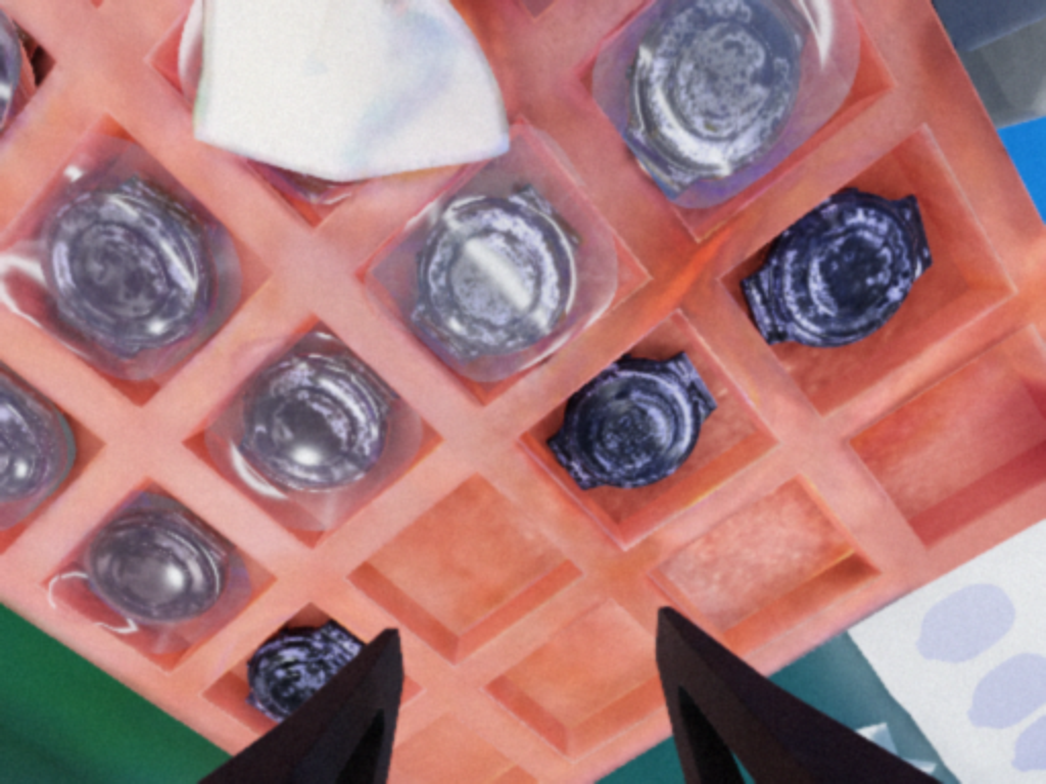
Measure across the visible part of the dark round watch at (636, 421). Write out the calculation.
Actual size: about 5.5 cm
Endpoints: (569, 473), (698, 374)
Size in pixels = sqrt((698 - 569)^2 + (473 - 374)^2) = 163 px
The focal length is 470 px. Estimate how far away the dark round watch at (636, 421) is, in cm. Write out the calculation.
Distance from the camera = focal length * actual size / size in pixels = 470 * 5.5 / 163 = 15.9 cm
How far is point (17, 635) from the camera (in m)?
0.205
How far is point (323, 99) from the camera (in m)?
0.117
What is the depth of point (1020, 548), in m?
0.197
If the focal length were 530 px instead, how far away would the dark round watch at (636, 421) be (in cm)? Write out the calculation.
Distance from the camera = focal length * actual size / size in pixels = 530 * 5.5 / 163 = 17.9 cm
